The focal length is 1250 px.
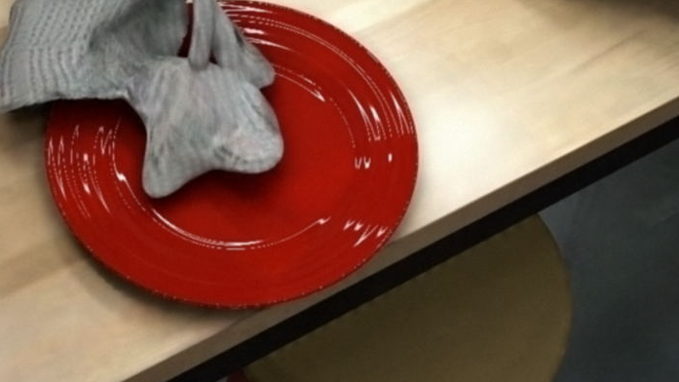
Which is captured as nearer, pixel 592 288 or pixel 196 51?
pixel 196 51

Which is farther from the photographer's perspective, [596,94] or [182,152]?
[596,94]

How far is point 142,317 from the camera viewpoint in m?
0.831

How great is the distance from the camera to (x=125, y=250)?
83.7 centimetres

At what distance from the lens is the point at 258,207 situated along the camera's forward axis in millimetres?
878

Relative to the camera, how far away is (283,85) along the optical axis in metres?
0.934

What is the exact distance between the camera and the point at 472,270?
1.243 m

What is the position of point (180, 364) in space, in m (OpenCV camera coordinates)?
(-0.106, 0.116, 0.836)

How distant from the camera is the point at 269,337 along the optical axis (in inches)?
36.23

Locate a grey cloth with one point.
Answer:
(114, 26)

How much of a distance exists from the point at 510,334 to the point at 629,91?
34.0 cm

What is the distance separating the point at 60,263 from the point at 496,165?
0.317 metres

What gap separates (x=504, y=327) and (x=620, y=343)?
806 millimetres

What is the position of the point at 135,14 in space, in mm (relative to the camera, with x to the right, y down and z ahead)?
(-146, -127, 899)

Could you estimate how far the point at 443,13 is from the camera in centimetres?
98.2

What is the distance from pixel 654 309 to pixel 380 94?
47.39 inches

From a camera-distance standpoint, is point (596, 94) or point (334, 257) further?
point (596, 94)

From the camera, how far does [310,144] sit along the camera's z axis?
90.8 cm
